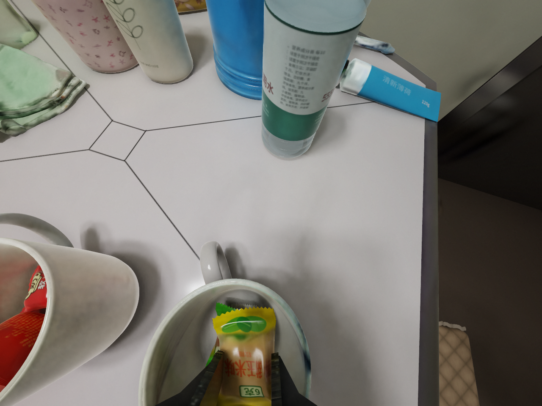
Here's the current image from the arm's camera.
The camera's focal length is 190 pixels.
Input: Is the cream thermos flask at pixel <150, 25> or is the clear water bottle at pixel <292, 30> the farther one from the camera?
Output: the cream thermos flask
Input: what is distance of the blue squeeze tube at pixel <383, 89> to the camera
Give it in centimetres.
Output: approx. 24.1 centimetres
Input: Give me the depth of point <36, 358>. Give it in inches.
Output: approx. 3.1 inches
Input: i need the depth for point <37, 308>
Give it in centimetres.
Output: approx. 11.3 centimetres
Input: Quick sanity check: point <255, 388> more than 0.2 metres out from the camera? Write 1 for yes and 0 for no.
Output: 0
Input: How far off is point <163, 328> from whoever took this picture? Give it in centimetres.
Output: approx. 9.6 centimetres
